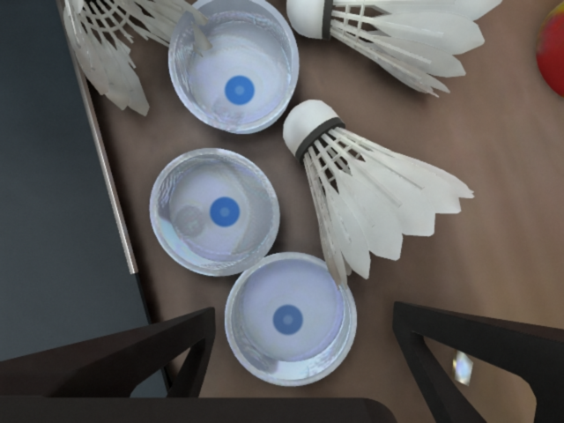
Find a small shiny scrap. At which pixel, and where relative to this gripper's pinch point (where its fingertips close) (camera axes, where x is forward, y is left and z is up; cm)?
(460, 362), offset (1.6, -8.5, -3.1)

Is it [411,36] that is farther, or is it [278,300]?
[278,300]

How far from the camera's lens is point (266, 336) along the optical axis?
13.0 cm

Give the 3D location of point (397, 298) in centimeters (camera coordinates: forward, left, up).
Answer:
(13.2, -6.3, -4.7)

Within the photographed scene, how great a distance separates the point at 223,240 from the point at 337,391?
0.337 feet

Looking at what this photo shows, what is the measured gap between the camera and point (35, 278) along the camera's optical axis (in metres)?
0.119

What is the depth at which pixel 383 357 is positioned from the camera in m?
0.132

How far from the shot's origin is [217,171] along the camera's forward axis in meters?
0.131

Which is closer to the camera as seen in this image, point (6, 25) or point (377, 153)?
point (377, 153)

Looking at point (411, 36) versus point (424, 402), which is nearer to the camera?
point (411, 36)

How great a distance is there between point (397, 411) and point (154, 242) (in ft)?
0.525

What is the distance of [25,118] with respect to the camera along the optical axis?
12.1cm

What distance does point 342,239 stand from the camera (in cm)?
9.6

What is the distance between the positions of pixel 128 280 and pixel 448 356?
173 mm

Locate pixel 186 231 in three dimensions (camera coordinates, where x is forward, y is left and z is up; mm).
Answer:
(131, 51, -11)

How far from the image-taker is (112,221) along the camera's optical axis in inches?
4.73

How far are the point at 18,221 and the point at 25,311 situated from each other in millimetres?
44

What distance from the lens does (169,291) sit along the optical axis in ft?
0.432

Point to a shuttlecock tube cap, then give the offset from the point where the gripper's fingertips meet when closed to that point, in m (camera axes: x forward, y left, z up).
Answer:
(227, 83), offset (0.018, 0.039, 0.119)

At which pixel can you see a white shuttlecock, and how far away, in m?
(389, 185), 0.089 m
